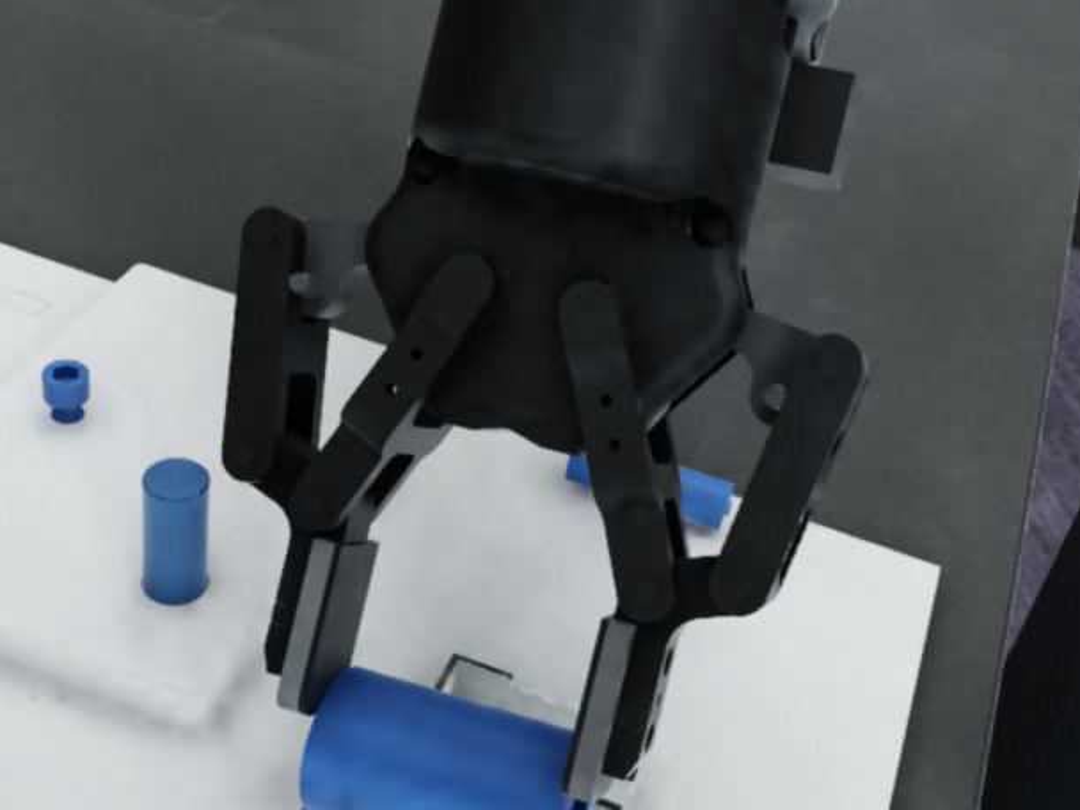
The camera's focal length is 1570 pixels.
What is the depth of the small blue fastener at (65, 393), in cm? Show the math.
Physical size ≈ 1.9 cm
Edges: (65, 358), (65, 424)
Apparent size = 424 − 358 = 66 px
Distance from the camera = focal length × physical size ÷ apparent size = 1570 × 1.9 ÷ 66 = 45.2 cm
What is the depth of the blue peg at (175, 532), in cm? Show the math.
Physical size ≈ 1.5 cm
Edges: (142, 532), (207, 532)
Apparent size = 207 − 142 = 65 px
Distance from the camera = focal length × physical size ÷ apparent size = 1570 × 1.5 ÷ 65 = 36.2 cm
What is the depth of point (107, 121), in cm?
60.9
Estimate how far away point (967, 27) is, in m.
0.823
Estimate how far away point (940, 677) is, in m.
0.450
